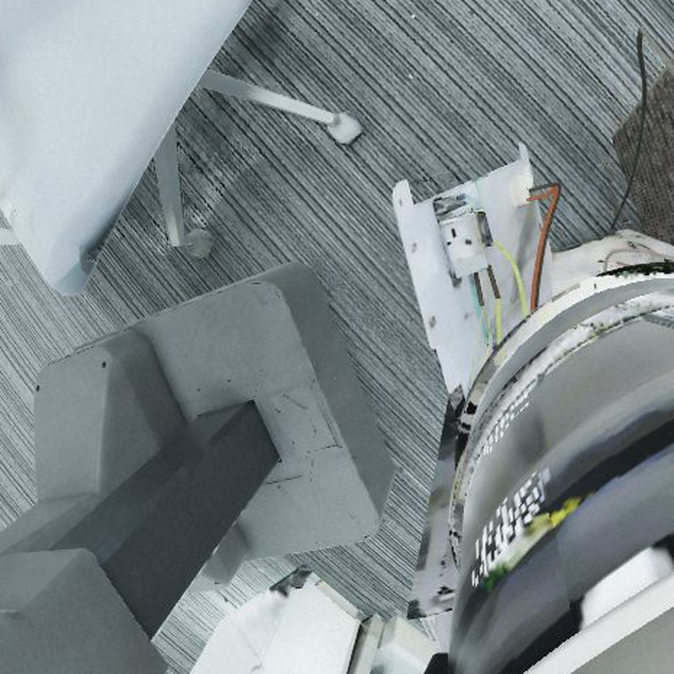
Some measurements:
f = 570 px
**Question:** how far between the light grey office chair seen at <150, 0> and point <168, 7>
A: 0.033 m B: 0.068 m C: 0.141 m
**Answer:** A

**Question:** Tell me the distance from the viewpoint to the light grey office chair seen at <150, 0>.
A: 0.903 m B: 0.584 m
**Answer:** B

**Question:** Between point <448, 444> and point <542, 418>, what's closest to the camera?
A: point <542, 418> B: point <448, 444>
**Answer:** A

